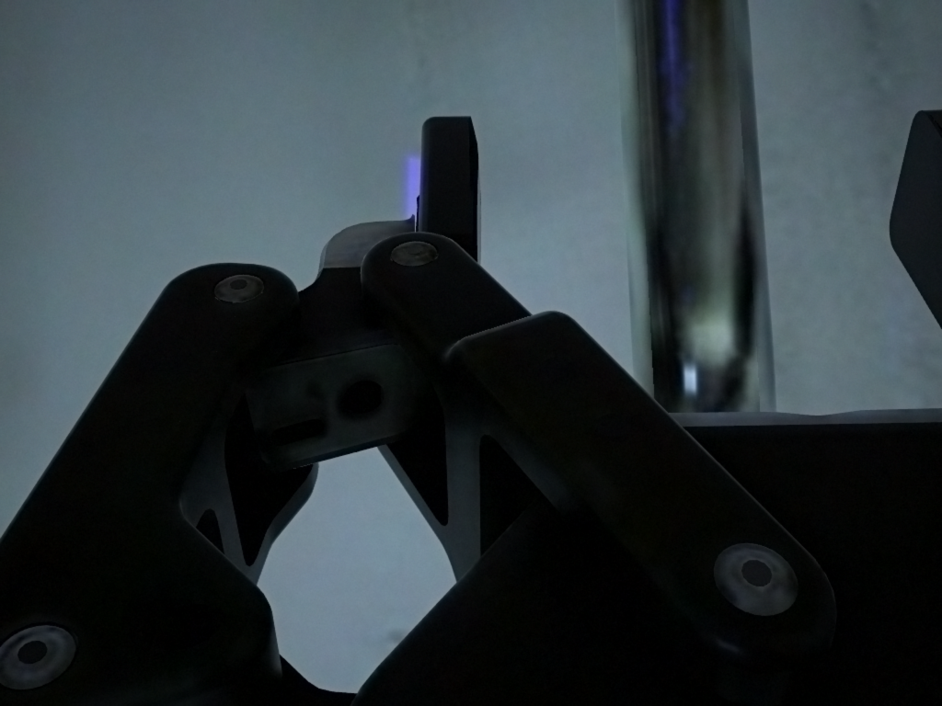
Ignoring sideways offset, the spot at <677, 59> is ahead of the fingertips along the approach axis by six millimetres.
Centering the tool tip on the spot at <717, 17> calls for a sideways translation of six millimetres to the right.
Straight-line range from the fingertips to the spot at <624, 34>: twenty-one millimetres.
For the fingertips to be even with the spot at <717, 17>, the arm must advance ten millimetres.
